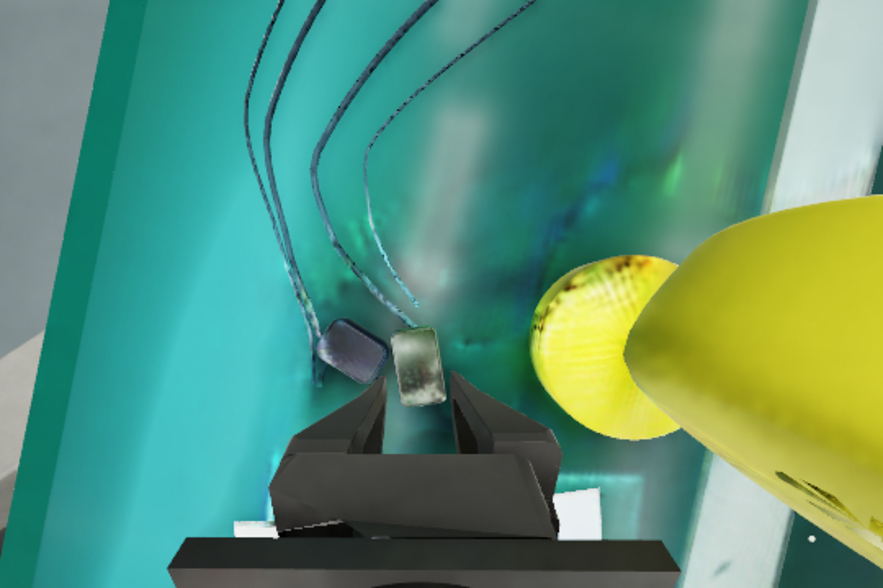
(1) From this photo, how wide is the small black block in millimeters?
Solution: 26 millimetres
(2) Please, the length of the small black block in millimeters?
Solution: 37 millimetres
